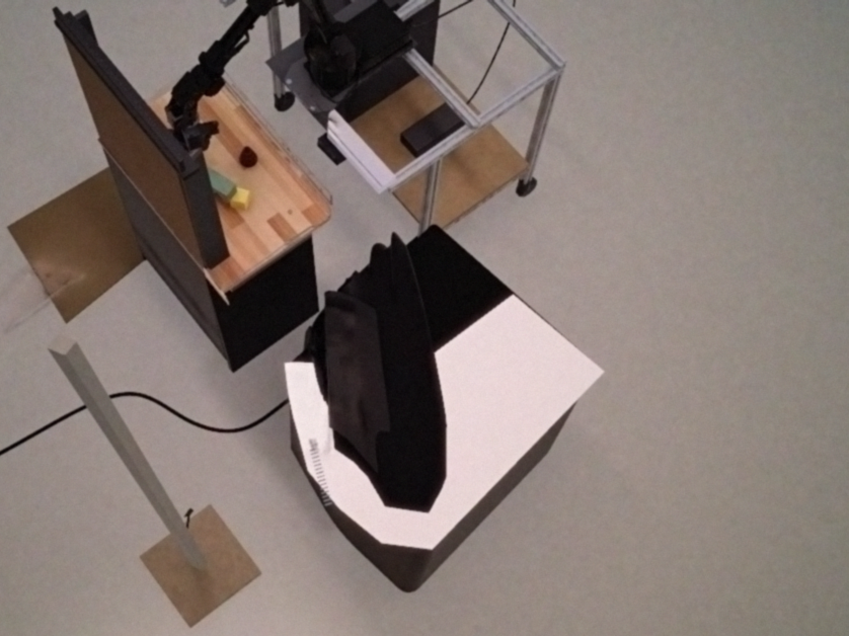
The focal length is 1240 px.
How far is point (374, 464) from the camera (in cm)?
210.0
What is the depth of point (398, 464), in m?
2.10
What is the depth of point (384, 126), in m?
2.73
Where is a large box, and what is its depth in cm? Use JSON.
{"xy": [491, 329], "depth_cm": 220.8}
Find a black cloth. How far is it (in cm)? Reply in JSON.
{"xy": [400, 462], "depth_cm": 209.7}
